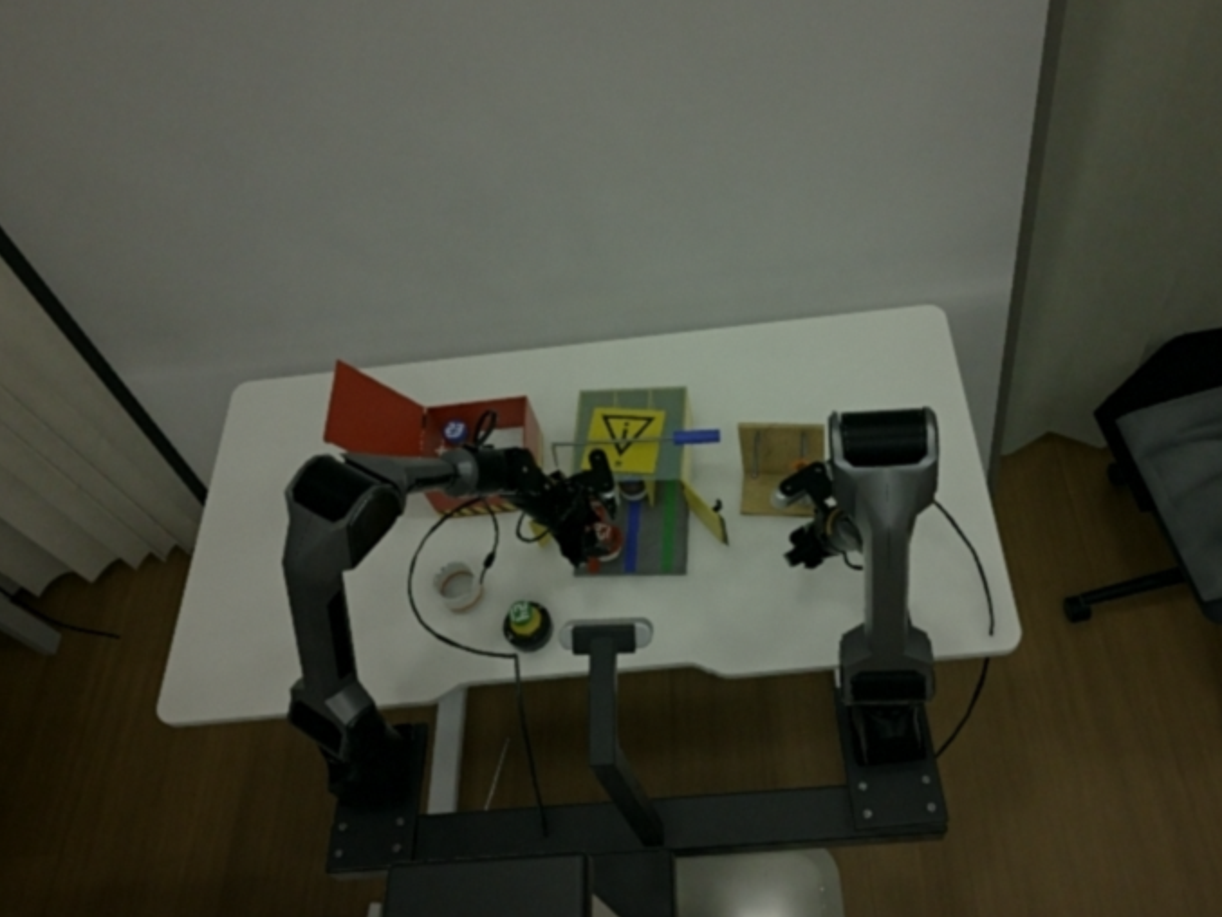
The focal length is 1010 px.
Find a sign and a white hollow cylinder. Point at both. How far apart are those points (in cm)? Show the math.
Sign: pixel (605, 428), depth ≈ 146.9 cm
White hollow cylinder: pixel (457, 592), depth ≈ 145.4 cm
Gap across the image ≈ 31.9 cm
Depth gap = 146.9 − 145.4 = 1.5 cm
Distance = √(gap across the image² + depth gap²) = √(31.9² + 1.5²) = 31.9 cm
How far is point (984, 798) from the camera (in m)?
1.909
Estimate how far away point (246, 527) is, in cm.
156.7
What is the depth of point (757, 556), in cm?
143.2
